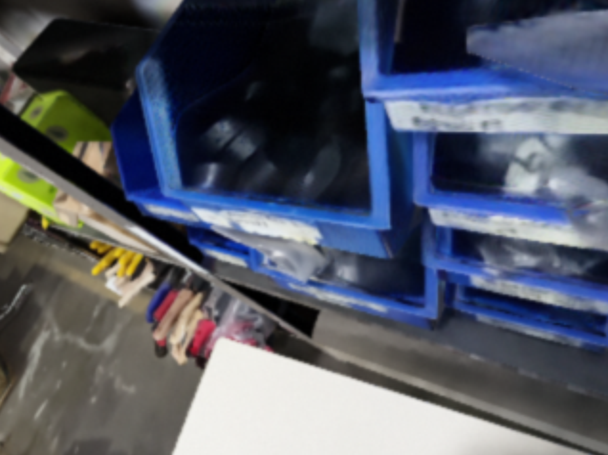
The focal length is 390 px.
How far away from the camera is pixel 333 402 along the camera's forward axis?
43.6 cm

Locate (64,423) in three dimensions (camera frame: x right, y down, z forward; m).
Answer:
(-0.933, 0.751, 1.465)

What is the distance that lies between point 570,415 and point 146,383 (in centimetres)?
127.6

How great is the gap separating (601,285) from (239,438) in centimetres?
39.4

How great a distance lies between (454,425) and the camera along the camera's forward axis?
380mm

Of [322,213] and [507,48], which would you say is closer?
[507,48]

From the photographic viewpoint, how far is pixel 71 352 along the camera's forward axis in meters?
1.641

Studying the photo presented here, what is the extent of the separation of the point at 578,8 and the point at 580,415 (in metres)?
0.684

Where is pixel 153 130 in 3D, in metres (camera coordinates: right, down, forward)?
(-0.129, -0.082, 0.323)

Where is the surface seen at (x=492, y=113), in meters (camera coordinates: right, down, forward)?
(0.072, -0.044, 0.155)

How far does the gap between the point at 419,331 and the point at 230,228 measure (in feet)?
0.818

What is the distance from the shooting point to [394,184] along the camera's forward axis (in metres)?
0.261

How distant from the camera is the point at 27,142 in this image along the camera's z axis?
0.408 metres

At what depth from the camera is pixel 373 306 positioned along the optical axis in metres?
0.419

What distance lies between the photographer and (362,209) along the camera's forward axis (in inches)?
10.02

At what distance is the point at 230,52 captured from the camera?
379 mm

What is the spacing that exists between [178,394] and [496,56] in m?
1.422

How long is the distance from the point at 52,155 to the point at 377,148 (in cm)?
39.3

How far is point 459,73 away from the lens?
0.483 feet
